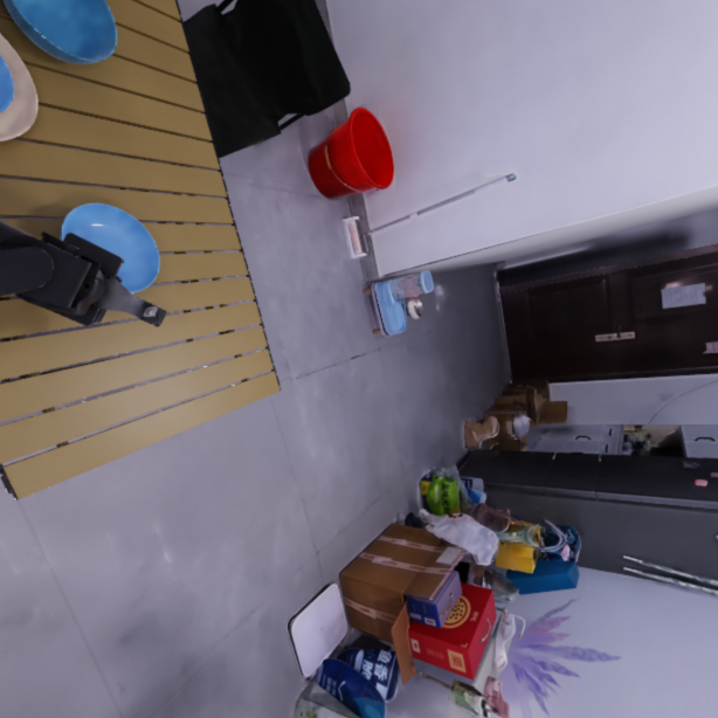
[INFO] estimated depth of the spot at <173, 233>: 79.4 cm
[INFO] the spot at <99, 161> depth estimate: 71.2 cm
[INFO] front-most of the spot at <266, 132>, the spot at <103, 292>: the spot at <103, 292>
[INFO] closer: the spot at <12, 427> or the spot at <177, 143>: the spot at <12, 427>
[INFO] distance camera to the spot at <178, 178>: 81.7 cm
